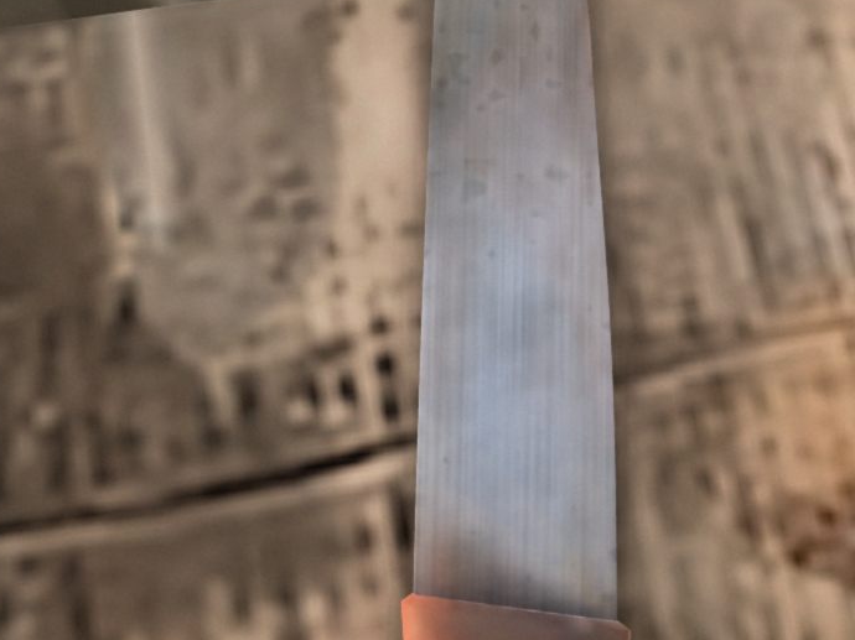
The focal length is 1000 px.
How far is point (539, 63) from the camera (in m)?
0.103
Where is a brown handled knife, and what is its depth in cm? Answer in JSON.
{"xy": [513, 159], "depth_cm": 10.1}
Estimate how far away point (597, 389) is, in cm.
9.8
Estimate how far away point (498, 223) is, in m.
0.101
